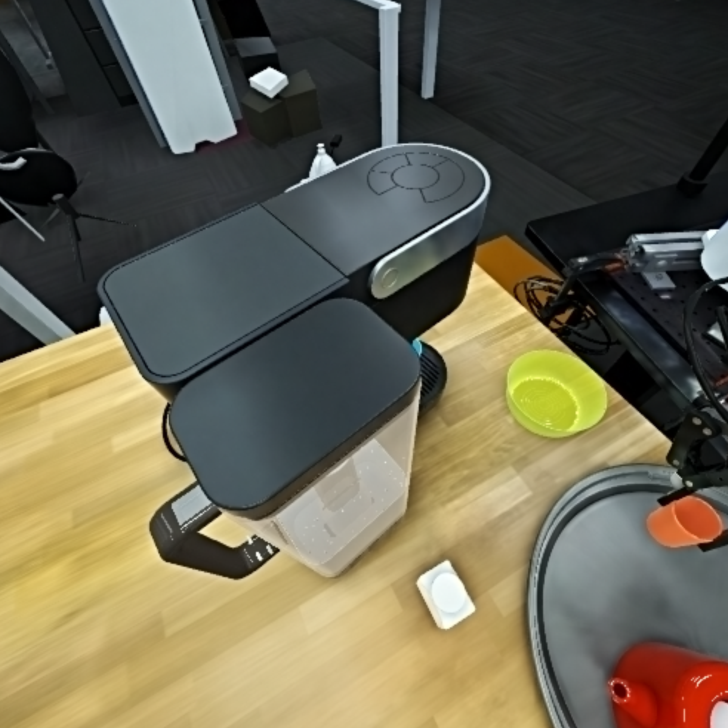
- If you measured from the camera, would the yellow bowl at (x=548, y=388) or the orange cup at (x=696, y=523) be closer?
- the orange cup
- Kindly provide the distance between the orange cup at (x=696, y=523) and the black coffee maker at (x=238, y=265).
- 46 centimeters
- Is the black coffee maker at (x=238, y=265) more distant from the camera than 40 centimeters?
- nope
